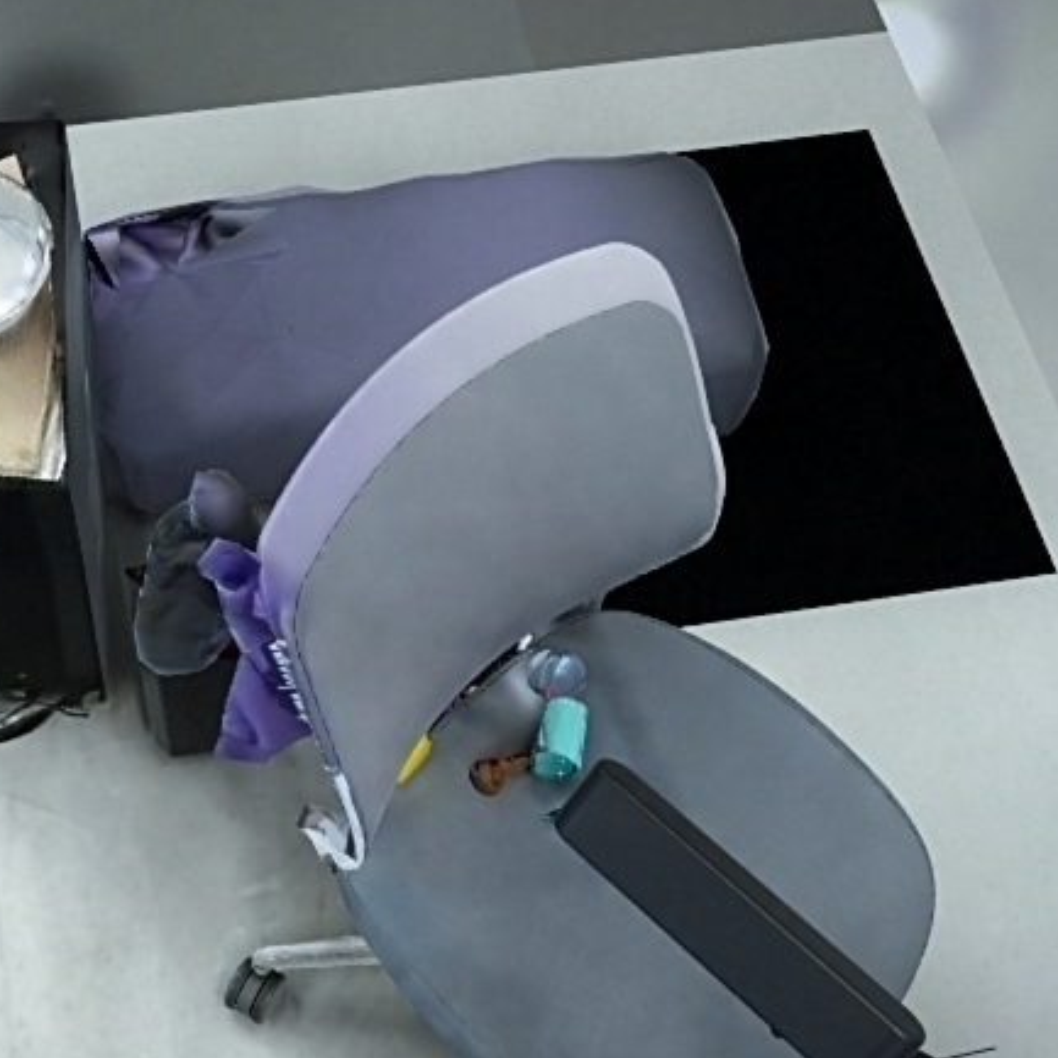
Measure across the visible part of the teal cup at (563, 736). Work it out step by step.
Physical span ≈ 8.1 cm
Opposite edges: (549, 779), (576, 699)
Span in the image = √((576 − 549)² + (779 − 699)²) = 84 px
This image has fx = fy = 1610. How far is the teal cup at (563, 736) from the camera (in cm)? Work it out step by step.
Depth = focal length × physical span / span in the image = 1610 × 8.1 / 84 = 155.2 cm
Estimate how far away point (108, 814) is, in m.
1.989
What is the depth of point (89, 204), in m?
2.433
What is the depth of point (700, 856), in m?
0.667
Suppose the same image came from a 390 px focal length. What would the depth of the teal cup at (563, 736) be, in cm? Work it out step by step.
Depth = focal length × physical span / span in the image = 390 × 8.1 / 84 = 37.6 cm
